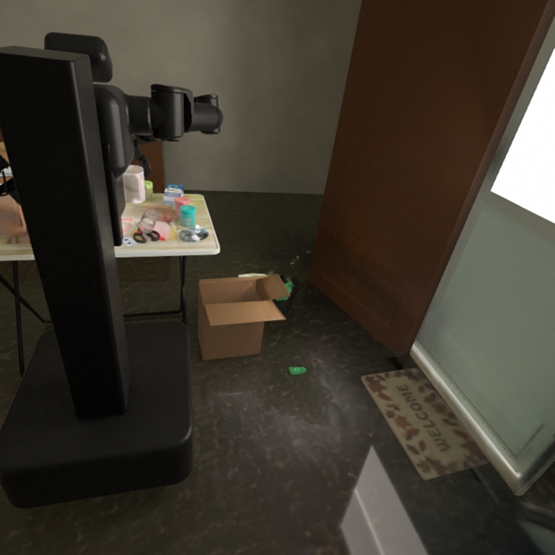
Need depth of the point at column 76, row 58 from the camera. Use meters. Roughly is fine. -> It's about 0.7 meters away.
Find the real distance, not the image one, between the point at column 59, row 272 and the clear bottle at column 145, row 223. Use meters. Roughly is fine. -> Estimated: 0.6 meters.
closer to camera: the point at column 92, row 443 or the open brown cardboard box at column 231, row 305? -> the point at column 92, row 443
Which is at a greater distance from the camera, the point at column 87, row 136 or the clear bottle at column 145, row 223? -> I'd go with the clear bottle at column 145, row 223.
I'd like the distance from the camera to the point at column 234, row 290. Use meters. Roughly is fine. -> The point at column 234, row 290 sits about 1.9 meters away.
